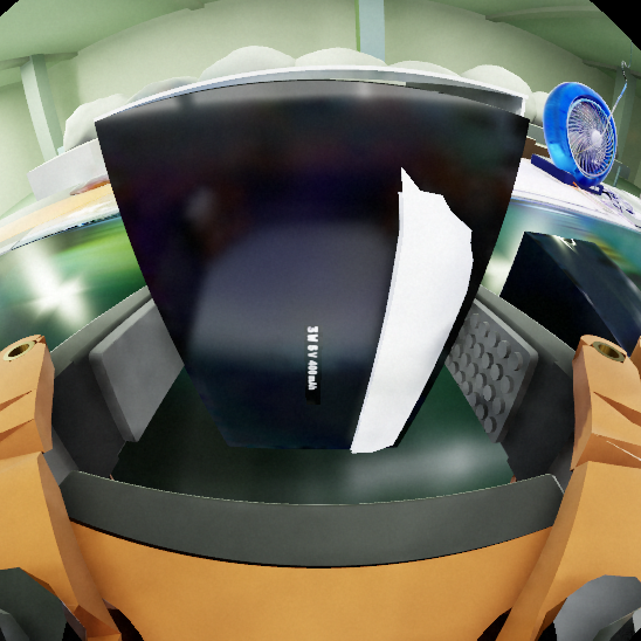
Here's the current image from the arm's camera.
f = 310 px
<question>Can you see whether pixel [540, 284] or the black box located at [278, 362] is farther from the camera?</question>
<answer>Looks like pixel [540, 284].</answer>
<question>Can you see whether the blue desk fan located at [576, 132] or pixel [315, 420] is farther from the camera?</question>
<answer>Looks like the blue desk fan located at [576, 132].</answer>
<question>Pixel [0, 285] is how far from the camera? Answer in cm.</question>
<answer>The camera is 26.6 centimeters from pixel [0, 285].</answer>
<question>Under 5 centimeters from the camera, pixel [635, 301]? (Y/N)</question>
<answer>N</answer>
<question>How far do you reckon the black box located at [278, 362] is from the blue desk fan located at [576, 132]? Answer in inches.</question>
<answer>Somewhere around 32.9 inches.</answer>
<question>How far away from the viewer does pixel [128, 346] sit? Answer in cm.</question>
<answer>Depth: 4.8 centimeters.</answer>
